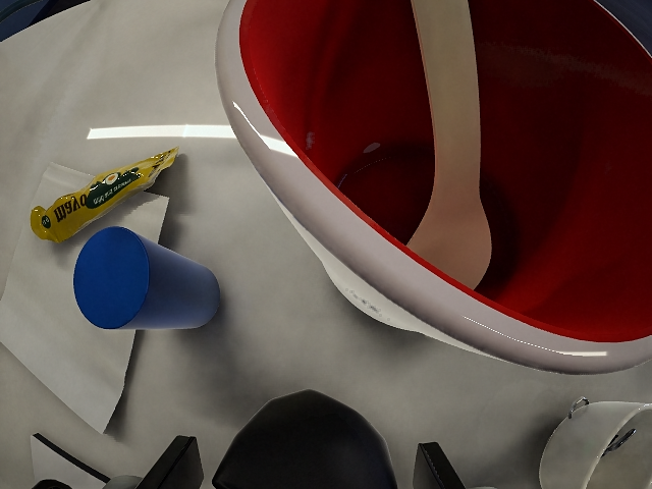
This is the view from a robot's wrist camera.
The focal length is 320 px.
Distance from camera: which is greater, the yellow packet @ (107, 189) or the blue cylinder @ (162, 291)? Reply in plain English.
Between the yellow packet @ (107, 189) and the blue cylinder @ (162, 291), the more distant from the lens is the yellow packet.
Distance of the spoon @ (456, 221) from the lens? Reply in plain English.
The z-distance from the camera to the spoon @ (456, 221) is 8.9cm.
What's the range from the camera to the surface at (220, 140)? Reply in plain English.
Looking through the camera, the surface at (220, 140) is about 15.0cm away.
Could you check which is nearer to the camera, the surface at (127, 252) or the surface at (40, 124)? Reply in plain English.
Between the surface at (127, 252) and the surface at (40, 124), the one that comes first in depth is the surface at (127, 252).
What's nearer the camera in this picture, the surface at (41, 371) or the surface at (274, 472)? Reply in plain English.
Comparing how far the surface at (41, 371) and the surface at (274, 472) are from the camera, the nearer is the surface at (274, 472).
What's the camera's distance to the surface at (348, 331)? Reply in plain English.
Relative to the camera, the surface at (348, 331) sits at a depth of 12.8cm.
